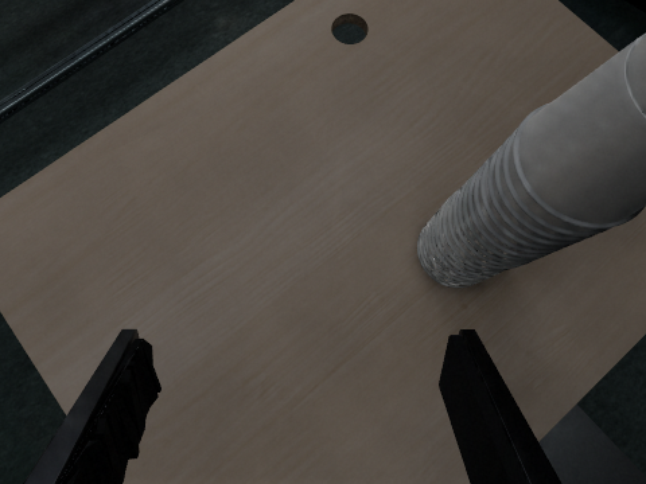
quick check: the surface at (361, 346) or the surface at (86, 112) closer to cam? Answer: The surface at (361, 346).
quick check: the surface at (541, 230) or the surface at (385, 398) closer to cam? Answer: The surface at (541, 230).
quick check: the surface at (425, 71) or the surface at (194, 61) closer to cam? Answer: The surface at (425, 71).
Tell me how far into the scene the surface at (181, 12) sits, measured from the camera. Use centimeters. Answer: 146.5cm.
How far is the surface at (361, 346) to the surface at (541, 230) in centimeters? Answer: 24.2cm.
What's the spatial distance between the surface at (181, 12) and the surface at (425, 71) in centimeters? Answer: 123.4cm.
